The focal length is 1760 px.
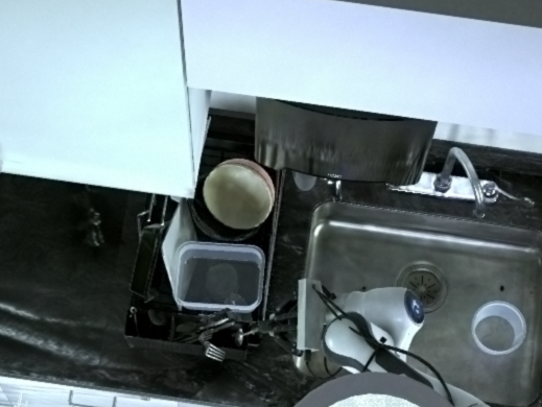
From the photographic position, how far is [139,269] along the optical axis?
11.488 ft

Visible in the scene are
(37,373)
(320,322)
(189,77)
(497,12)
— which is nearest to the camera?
(497,12)

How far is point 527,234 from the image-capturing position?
12.503 ft

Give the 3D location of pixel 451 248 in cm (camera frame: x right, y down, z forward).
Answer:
(40.1, 10.1, 390.2)

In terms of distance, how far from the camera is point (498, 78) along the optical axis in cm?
254.9

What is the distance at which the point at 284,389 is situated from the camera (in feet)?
12.012

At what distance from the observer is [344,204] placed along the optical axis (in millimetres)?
3793

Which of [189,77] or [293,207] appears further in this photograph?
[293,207]

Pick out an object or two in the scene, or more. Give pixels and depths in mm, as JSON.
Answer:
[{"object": "beige bowl", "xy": [226, 190], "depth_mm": 3644}, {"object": "clear rectangular plastic container", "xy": [222, 284], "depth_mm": 3591}, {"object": "clear white plastic tub", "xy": [520, 322], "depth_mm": 3800}]

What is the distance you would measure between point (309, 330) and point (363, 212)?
26.08 inches

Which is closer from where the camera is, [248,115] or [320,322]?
[320,322]

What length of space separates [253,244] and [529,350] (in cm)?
65.2

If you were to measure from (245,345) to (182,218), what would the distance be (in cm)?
29.8

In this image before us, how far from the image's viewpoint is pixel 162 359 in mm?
3677

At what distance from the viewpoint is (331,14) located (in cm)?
241.7

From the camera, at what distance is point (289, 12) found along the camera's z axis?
2430 mm

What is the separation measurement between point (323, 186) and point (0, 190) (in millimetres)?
697

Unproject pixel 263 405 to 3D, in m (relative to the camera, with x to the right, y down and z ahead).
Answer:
(-0.015, 0.421, 3.650)
